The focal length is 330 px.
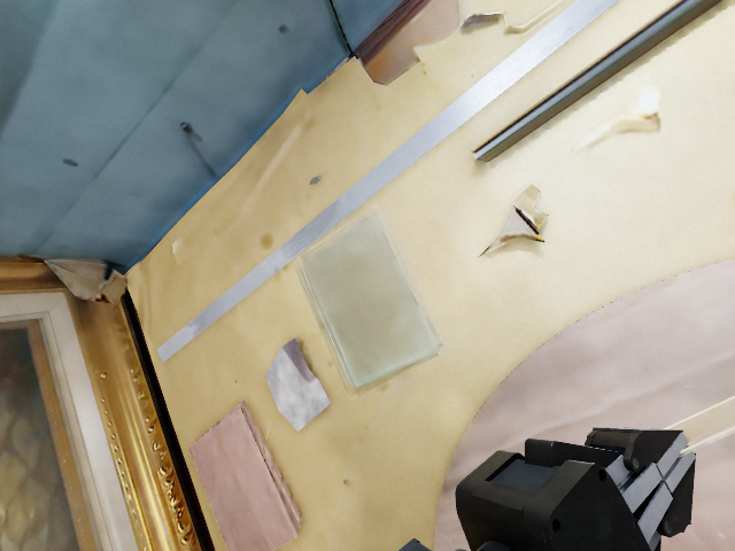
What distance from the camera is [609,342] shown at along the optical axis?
0.295 m

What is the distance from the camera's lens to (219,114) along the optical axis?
454 mm

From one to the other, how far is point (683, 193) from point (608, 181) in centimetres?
5.5

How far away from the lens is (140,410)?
1.751 feet

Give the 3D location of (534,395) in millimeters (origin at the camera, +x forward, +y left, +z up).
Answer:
(319, -162, -116)

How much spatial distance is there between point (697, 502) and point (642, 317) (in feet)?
0.494

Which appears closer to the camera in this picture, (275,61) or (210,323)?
(275,61)

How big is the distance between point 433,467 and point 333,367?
160 mm

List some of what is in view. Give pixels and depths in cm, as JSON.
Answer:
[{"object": "steel ruler", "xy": [436, 126], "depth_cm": 37.3}, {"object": "jagged beige-grey scrap", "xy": [528, 232], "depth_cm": 32.1}, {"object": "dark grey strip", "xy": [564, 93], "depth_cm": 30.5}, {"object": "small pinkish-brown panel", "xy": [226, 452], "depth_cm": 46.9}]

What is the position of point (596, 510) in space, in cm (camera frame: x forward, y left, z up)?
(12.8, -8.9, -9.1)

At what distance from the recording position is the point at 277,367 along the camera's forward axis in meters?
0.454

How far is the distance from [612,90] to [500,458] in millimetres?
338

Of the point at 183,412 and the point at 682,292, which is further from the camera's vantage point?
the point at 183,412

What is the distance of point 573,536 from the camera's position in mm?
120

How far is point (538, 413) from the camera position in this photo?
1.040 ft

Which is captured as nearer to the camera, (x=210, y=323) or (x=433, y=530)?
(x=433, y=530)

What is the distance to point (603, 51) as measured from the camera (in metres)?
0.310

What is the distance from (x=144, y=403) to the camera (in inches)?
21.34
